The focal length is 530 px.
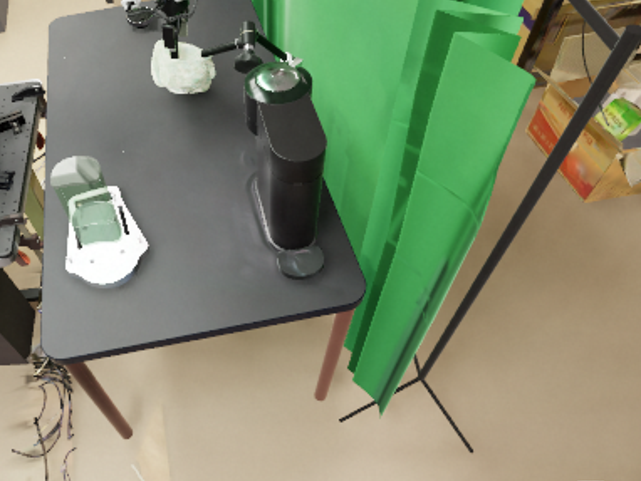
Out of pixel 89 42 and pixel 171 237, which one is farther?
pixel 89 42

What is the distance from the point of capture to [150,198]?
1.245 metres

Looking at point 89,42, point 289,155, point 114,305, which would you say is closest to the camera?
point 289,155

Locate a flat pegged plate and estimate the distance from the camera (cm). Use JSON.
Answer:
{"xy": [125, 260], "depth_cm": 110.8}

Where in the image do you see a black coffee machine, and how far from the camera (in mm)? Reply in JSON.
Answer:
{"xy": [284, 148], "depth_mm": 963}

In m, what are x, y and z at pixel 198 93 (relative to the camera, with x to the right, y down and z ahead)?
(-0.351, -0.425, 1.485)

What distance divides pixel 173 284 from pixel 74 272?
22.2 cm

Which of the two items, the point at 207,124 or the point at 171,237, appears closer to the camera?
the point at 171,237

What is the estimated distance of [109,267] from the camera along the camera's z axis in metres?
1.095

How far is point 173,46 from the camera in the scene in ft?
4.026

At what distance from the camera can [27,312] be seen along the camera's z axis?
1.726 metres

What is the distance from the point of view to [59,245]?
3.747 feet

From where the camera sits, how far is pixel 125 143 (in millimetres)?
1349

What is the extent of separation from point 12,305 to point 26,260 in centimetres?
44.2

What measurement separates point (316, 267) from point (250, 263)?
0.142 meters

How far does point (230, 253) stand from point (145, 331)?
25.7 centimetres

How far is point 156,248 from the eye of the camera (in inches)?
45.71

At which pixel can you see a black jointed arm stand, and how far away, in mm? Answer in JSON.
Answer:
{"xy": [249, 34], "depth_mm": 1270}

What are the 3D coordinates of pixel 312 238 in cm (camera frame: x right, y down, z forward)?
(-2.3, -0.4, 117.9)

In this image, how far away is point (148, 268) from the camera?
1.128m
